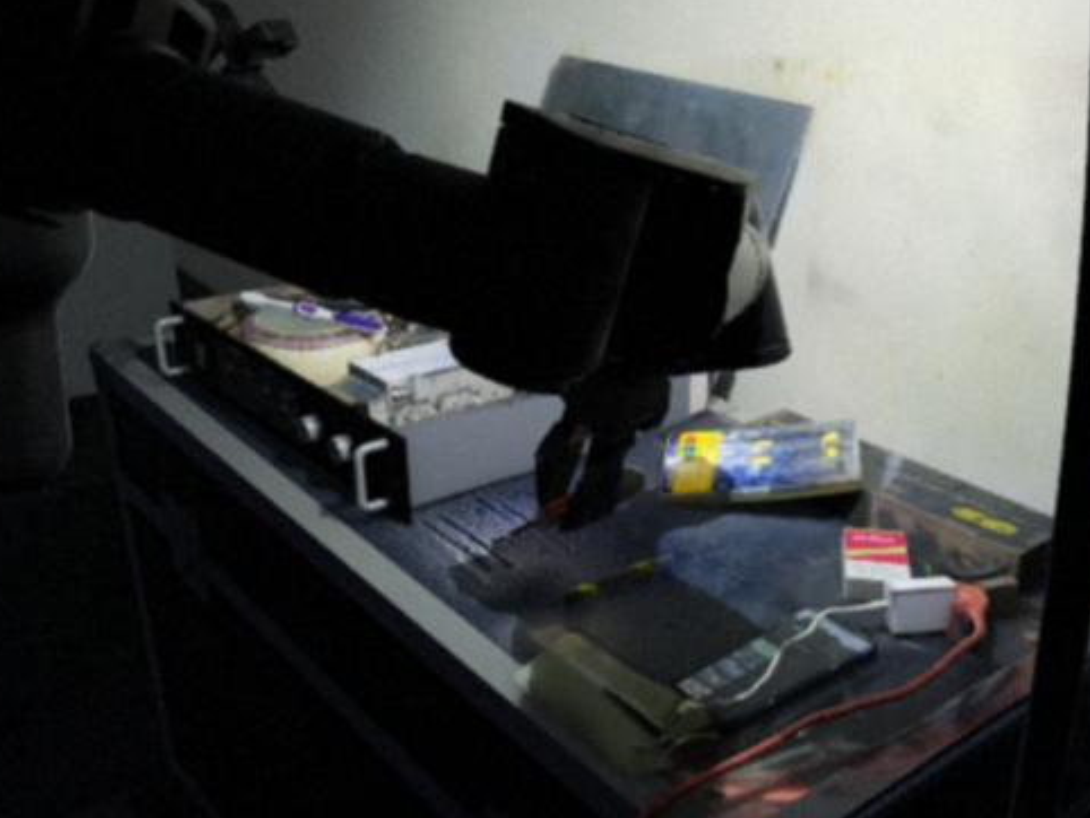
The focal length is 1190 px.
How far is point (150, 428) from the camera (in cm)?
137.7
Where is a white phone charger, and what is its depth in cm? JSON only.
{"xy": [919, 608], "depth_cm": 99.0}
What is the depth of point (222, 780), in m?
1.57
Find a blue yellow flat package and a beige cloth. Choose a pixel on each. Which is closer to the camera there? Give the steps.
Blue yellow flat package: at (727, 455), depth ~ 120.0 cm
Beige cloth: at (604, 719), depth ~ 86.0 cm
Compare the depths: 86.0 < 120.0
Closer: beige cloth
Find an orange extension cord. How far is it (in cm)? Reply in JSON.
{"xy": [973, 627], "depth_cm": 96.9}
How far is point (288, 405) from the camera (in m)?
1.22
